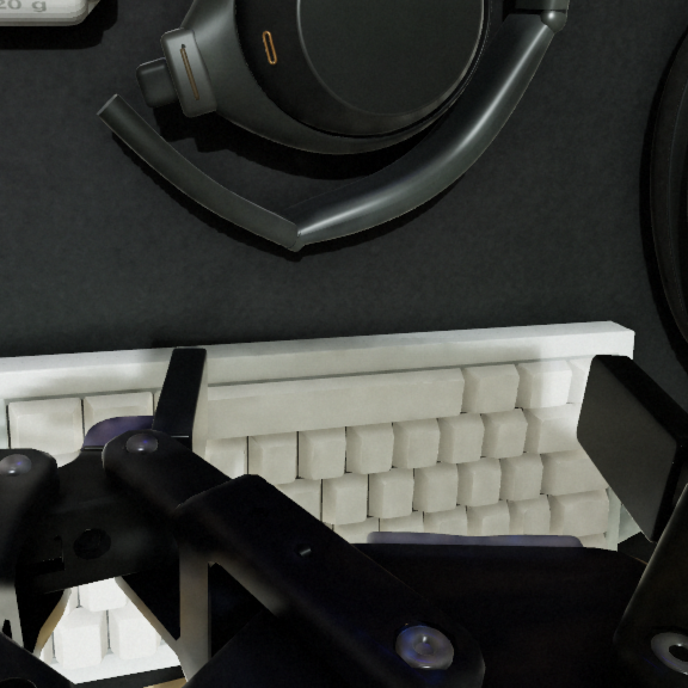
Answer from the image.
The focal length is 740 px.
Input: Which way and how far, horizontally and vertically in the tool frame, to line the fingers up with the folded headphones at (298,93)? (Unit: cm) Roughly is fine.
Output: left by 2, then up by 6
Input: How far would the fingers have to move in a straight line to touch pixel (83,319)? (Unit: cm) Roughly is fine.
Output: 13
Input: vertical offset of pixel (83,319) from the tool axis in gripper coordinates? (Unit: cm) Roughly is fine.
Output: down by 2
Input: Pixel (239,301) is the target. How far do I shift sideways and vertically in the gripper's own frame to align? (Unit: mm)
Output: left by 40, then down by 20
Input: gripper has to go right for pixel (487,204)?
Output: Yep.
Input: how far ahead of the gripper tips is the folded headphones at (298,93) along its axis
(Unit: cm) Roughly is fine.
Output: 6
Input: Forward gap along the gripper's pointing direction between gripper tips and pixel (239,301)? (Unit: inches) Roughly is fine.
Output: 4
